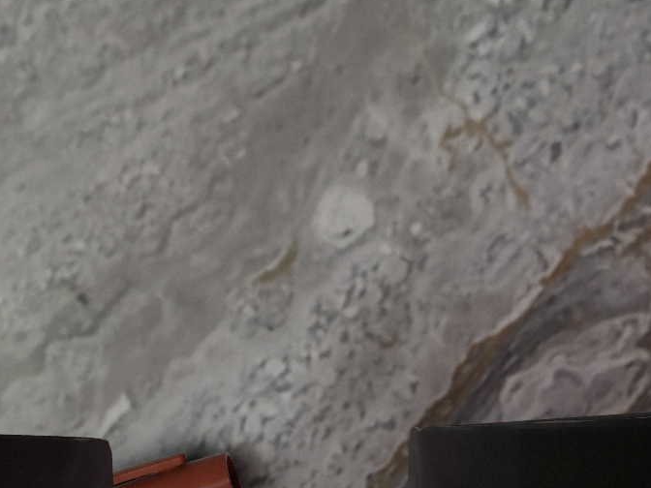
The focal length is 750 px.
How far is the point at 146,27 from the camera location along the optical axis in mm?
121

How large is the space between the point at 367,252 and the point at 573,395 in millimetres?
48

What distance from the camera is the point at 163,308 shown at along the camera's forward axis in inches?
5.08

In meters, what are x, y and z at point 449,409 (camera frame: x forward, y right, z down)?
(0.139, 0.023, 0.030)

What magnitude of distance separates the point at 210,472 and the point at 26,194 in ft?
0.18

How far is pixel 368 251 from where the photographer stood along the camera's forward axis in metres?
0.13

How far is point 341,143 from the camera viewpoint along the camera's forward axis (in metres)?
0.13

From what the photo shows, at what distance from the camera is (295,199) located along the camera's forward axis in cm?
12.8

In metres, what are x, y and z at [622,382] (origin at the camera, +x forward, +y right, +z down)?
(0.142, 0.056, 0.026)

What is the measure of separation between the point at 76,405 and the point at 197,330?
0.02 metres

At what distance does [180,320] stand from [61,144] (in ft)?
0.11

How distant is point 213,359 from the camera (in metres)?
0.13

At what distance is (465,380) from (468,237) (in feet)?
0.09

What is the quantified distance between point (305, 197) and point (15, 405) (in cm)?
6.1

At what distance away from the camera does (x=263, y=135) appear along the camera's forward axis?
0.13 meters

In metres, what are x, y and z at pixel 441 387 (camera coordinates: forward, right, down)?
(0.138, 0.021, 0.026)

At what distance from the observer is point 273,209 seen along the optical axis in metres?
0.13

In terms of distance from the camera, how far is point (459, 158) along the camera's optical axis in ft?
0.43
